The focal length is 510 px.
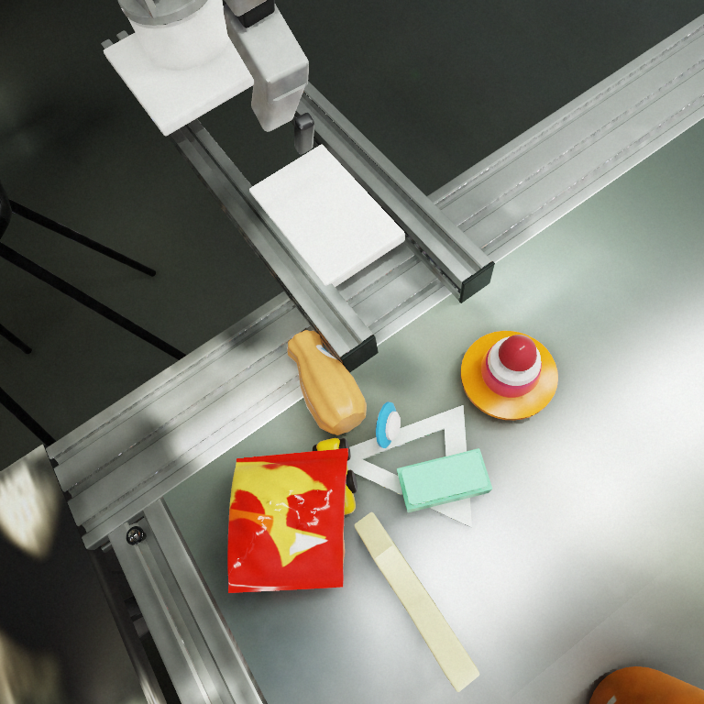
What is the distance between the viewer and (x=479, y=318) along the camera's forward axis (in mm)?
391

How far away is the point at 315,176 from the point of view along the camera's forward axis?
42.4cm

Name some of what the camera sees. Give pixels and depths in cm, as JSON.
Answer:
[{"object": "mint toy brick", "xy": [445, 475], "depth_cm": 32.2}, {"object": "round tiered toy", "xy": [509, 367], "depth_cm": 31.9}, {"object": "cream angled bar", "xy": [452, 657], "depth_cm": 27.0}]

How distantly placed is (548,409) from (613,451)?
0.160ft

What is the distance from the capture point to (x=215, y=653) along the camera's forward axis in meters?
0.324

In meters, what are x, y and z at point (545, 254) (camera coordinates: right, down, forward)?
(0.155, -0.078, 0.405)

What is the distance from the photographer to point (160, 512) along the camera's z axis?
1.192 ft

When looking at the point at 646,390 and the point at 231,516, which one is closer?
the point at 231,516

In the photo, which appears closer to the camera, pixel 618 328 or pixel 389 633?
pixel 389 633

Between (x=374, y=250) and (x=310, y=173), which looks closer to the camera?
(x=374, y=250)

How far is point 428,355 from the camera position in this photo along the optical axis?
384 mm

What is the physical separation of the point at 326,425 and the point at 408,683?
0.533 feet

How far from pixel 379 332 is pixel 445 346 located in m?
0.053

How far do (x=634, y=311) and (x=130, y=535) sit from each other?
399 millimetres

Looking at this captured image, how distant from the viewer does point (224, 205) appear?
0.429 m

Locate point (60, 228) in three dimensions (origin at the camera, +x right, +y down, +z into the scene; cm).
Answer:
(-59.7, -25.3, 103.9)

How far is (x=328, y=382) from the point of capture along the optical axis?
1.141ft

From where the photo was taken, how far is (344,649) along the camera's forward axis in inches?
12.40
